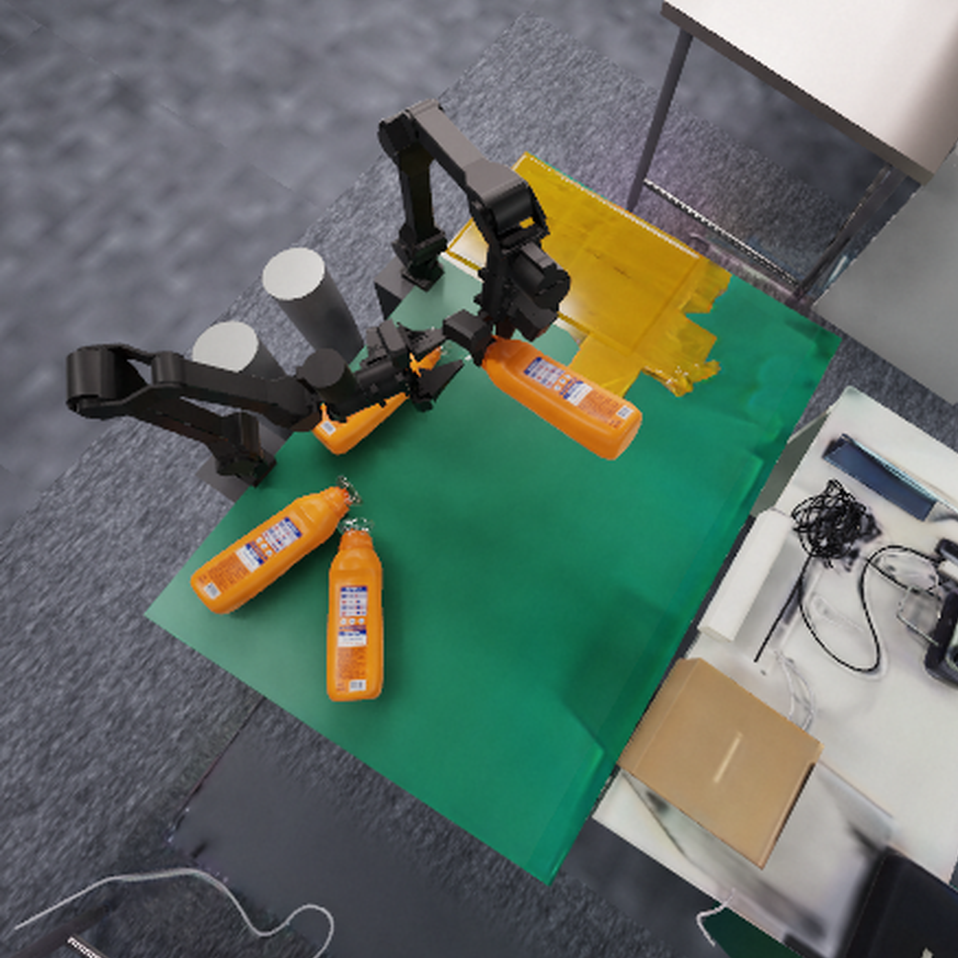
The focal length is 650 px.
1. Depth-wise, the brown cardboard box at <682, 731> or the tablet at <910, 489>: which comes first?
the brown cardboard box
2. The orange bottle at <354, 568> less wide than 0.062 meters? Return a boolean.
false
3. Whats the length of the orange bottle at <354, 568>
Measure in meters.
0.267 meters
